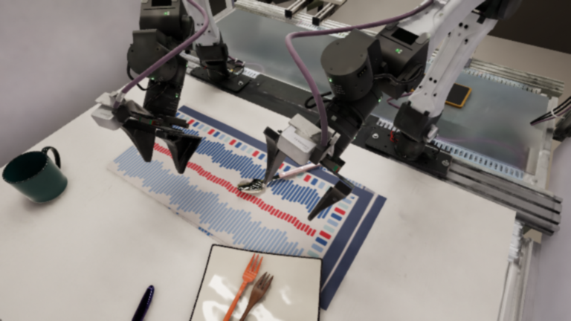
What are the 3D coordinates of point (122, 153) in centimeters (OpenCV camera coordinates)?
(-41.5, -1.8, 79.4)

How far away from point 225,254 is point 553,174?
82.1 cm

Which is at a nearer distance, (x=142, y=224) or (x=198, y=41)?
(x=142, y=224)

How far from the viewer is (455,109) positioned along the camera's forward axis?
867mm

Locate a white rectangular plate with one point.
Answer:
(219,285)

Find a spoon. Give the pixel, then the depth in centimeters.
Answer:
(251, 186), 70.9 centimeters

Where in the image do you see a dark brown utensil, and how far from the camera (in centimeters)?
(255, 298), 54.3 centimeters

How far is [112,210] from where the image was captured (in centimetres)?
69.1

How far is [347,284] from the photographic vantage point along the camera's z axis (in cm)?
57.4

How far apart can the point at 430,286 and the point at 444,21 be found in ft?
1.458

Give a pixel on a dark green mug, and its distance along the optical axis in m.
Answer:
[39,189], 0.672 m

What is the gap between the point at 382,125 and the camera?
0.839 metres

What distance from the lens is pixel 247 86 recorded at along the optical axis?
966 millimetres

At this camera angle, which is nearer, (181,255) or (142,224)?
(181,255)

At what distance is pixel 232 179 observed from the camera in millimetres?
732

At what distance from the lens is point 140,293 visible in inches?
22.67

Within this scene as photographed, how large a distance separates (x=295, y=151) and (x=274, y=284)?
32.1 centimetres

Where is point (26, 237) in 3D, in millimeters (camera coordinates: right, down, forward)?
(-544, 162, 656)

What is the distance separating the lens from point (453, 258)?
59.9 centimetres

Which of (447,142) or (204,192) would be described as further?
(447,142)

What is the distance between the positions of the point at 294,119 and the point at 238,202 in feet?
1.216

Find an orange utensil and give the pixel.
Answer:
(247, 276)
